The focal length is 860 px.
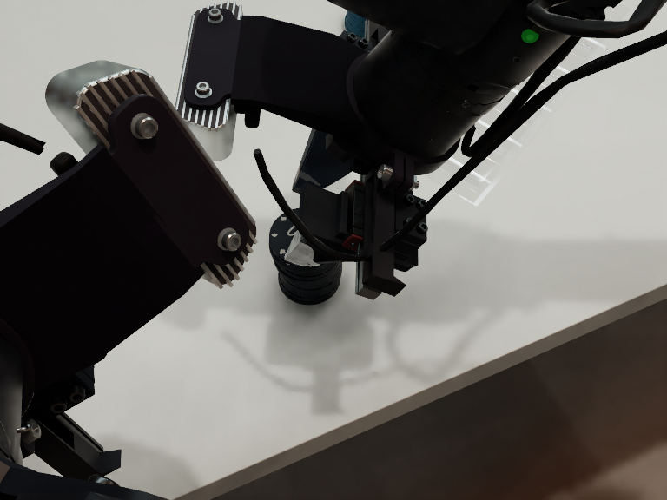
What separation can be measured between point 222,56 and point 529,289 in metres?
0.26

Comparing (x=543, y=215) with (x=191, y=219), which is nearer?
(x=191, y=219)

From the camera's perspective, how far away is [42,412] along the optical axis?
288mm

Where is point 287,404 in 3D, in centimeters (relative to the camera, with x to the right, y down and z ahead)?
(-2.6, 8.8, 48.7)

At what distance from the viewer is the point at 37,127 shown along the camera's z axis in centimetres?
59.9

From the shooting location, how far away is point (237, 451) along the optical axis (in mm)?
472

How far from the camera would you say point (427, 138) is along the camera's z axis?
1.219 ft

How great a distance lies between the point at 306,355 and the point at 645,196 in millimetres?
252

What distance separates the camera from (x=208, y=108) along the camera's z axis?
1.173 feet

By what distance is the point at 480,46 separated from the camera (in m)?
0.33

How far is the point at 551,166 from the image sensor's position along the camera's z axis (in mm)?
583

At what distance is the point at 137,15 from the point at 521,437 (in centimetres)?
86.2

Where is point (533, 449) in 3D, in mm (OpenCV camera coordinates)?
(291, 290, 1247)

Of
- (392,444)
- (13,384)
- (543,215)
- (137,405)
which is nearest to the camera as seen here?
(13,384)

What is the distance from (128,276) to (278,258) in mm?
245

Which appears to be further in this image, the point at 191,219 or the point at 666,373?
the point at 666,373

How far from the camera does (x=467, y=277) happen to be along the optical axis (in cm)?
53.4
